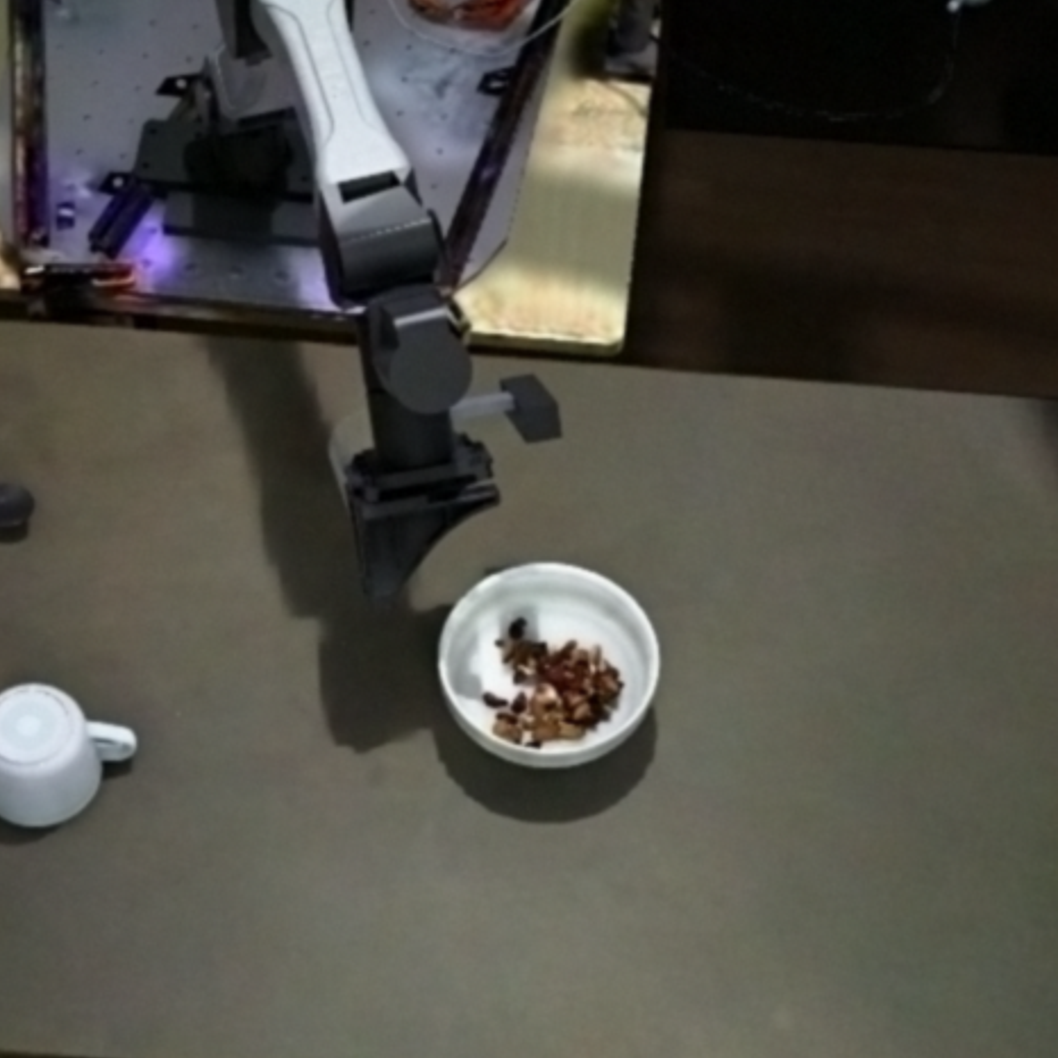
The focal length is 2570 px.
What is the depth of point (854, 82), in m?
3.507
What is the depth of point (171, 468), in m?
2.055
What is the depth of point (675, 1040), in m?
1.807
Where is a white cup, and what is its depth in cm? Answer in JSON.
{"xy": [48, 766], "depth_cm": 183.3}
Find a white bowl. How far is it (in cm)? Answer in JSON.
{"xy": [552, 616], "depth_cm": 196.0}
